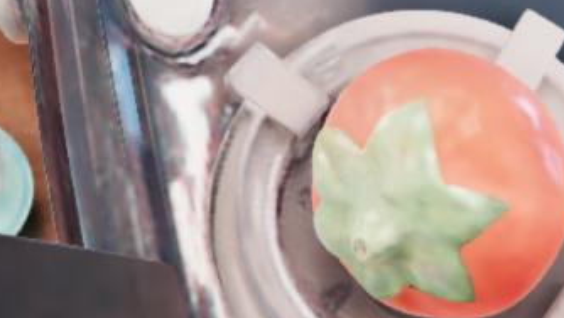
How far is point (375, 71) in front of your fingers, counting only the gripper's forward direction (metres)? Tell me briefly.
About 0.015 metres along the axis.

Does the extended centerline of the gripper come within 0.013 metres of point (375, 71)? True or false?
False

